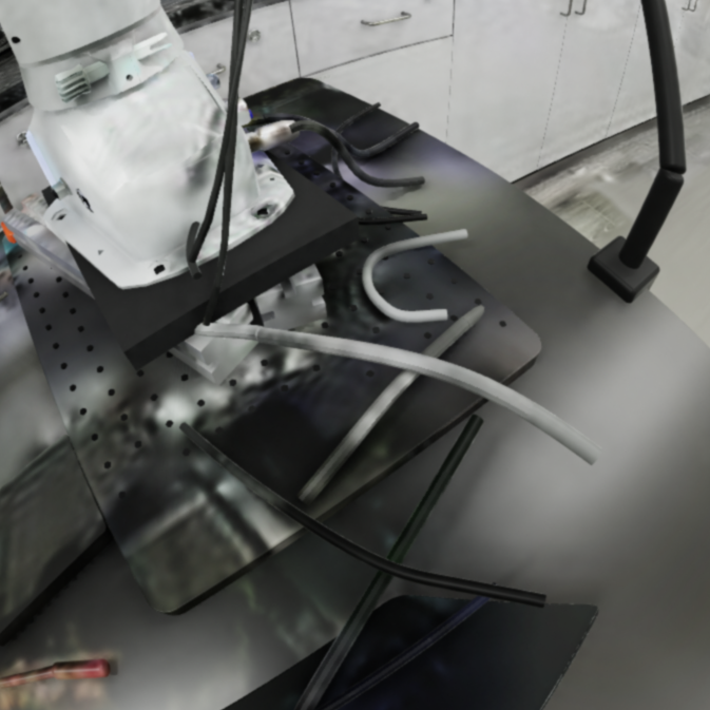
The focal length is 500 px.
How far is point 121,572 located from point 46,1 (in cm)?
36.3

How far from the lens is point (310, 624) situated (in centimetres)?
25.8

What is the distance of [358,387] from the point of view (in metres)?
0.33

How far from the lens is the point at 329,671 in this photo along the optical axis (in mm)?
194

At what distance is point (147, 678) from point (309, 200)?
1.079ft

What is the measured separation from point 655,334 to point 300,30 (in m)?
0.75

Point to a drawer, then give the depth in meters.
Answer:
(320, 18), 0.764 meters

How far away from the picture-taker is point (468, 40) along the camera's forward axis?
99.9 cm

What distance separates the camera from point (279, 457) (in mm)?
300

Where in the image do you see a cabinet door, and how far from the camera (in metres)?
(516,29), 1.051 metres

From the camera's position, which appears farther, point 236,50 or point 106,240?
point 106,240

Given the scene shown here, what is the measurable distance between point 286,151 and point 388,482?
1.139 feet

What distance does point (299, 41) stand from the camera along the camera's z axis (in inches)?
30.53

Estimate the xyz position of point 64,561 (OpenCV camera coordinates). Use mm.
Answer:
(-182, 128, 261)

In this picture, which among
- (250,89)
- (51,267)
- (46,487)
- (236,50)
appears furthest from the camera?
(250,89)

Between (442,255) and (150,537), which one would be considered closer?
(150,537)

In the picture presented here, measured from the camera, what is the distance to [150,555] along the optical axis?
26.5 centimetres

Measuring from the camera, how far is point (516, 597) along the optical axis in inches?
7.56

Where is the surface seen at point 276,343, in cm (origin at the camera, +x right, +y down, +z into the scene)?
(-4.1, -0.6, 26.5)
